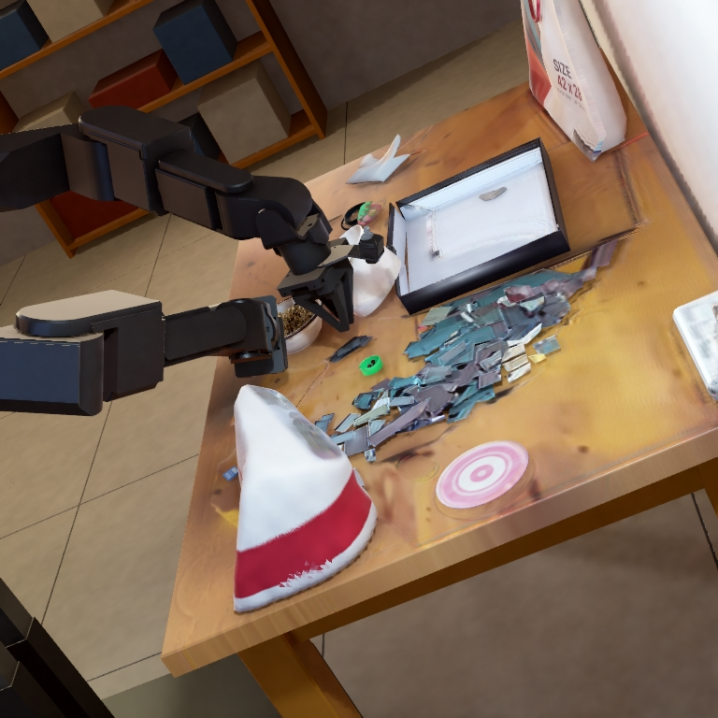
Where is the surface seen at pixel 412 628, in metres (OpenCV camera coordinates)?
(0.100, 0.499, 2.536)

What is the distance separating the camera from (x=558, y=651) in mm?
2308

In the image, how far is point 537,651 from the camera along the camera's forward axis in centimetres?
233.3

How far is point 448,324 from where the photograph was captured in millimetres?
1761

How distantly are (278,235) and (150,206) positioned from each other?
20.9cm

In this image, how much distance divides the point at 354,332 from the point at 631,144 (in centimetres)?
48.8

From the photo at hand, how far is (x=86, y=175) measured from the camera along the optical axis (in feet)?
6.07

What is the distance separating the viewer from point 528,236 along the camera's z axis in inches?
73.78

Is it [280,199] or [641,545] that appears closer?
[280,199]

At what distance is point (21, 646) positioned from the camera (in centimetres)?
193.7

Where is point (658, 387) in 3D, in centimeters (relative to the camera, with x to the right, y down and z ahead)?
(31.5, 3.0, 144.2)

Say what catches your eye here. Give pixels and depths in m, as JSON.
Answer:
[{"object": "pink round mat", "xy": [474, 466], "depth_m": 1.477}, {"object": "white paper shopping bag", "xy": [581, 105], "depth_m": 2.022}, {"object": "teal scrap", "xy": [442, 337], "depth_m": 1.734}]

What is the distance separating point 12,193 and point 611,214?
31.40 inches

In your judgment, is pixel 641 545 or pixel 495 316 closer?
pixel 495 316

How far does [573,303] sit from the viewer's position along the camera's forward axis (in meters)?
1.67

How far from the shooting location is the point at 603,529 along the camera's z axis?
2.51 m

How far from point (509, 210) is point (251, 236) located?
17.54 inches

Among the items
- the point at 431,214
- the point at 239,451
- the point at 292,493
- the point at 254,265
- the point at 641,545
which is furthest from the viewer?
the point at 641,545
